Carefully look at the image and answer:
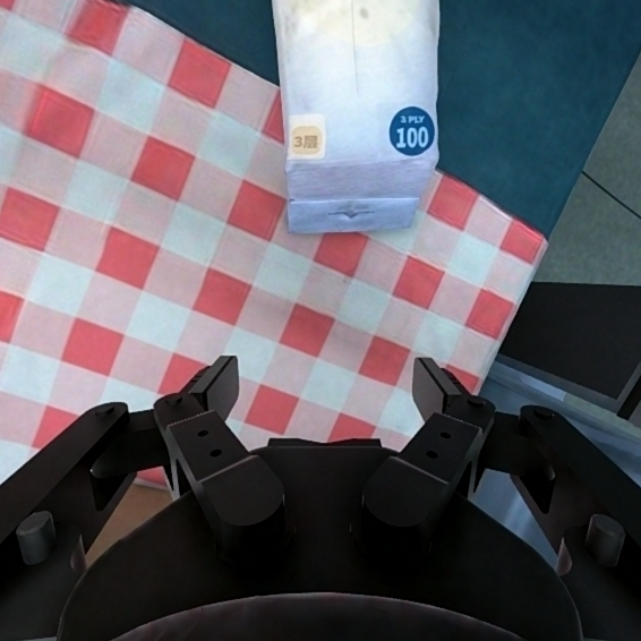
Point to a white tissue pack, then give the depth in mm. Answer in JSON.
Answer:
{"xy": [375, 63], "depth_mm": 168}

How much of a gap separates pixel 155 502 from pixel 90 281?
0.646 feet

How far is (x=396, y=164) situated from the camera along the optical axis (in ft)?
0.614

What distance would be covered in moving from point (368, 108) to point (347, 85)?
0.017 m

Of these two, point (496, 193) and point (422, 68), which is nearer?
point (422, 68)

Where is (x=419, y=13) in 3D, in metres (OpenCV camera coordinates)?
(0.058, -0.178, 0.168)

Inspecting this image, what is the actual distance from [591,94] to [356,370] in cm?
34.5

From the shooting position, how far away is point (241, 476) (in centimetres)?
6.3

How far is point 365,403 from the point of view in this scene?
303mm

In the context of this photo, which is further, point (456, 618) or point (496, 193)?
point (496, 193)

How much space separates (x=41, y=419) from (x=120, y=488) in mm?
257

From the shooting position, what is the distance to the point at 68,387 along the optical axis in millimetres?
276

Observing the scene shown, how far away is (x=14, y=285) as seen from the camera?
25.9 cm

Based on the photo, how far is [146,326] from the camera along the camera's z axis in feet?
0.896

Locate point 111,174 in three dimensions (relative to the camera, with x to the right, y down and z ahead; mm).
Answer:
(-169, -119, 252)

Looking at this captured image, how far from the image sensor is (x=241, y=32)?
0.243 m

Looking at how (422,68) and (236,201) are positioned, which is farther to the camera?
(236,201)

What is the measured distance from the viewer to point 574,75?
0.271 m
